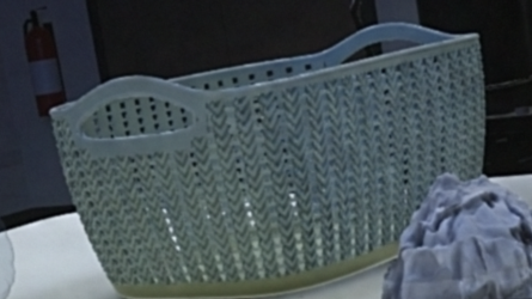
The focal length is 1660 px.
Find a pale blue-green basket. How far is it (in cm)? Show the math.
Position in the image: (370, 207)
Edge pixels: (76, 211), (484, 127)
Size in pixels = √((484 - 76)² + (211 - 127)²) = 417 px
True size ≈ 20.6 cm
Depth = focal length · true size / size in pixels = 1660 · 20.6 / 417 = 82.0 cm
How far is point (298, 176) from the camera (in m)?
0.719
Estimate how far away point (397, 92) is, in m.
0.763
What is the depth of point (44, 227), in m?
1.140
